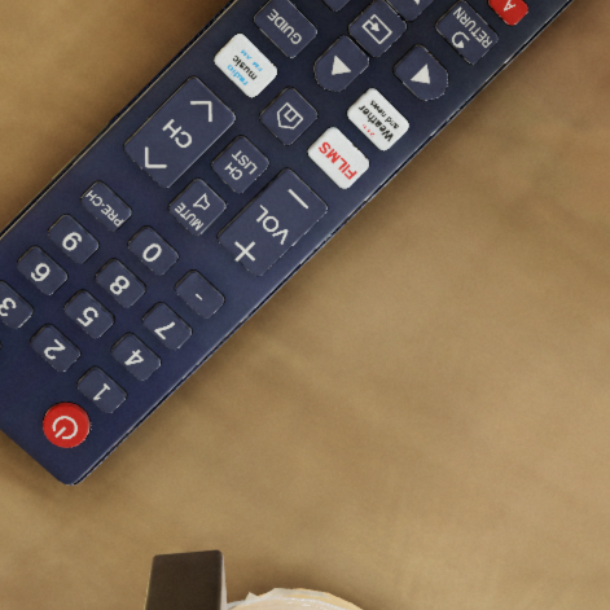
Say the depth of the point at 104,428.
(a) 20.5 inches (b) 62.4 inches (c) 35.7 inches (d) 11.7 inches
-> (d) 11.7 inches
The point at 183,574 or the point at 106,8: which one is nearer the camera?
(a) the point at 106,8 (b) the point at 183,574
-> (b) the point at 183,574
depth from camera for the point at 292,504
(a) 33.0 inches (b) 20.5 inches (c) 12.8 inches
-> (c) 12.8 inches
what depth is the point at 545,167 at
(a) 12.0 inches (b) 21.1 inches
-> (a) 12.0 inches
distance camera the point at 263,381
(a) 22.3 inches (b) 7.0 inches (c) 12.5 inches
-> (c) 12.5 inches
What distance is the point at 566,601 from the camera at?
(a) 24.9 inches (b) 13.0 inches (c) 3.6 inches (d) 6.8 inches
-> (b) 13.0 inches
